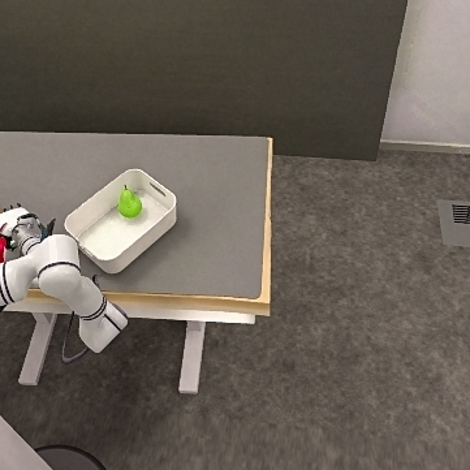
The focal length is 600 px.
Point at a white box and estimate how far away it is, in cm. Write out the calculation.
Position in the image: (110, 235)
Endpoints: (84, 252), (162, 185)
Span in pixels = sqrt((162 - 84)^2 + (252 - 185)^2) = 103 px
Physical span: about 29.7 cm
Distance = focal length * physical span / span in pixels = 600 * 29.7 / 103 = 173.0 cm
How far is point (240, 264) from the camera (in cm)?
169.4
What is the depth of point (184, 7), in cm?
241.4
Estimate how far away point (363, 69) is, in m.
2.54
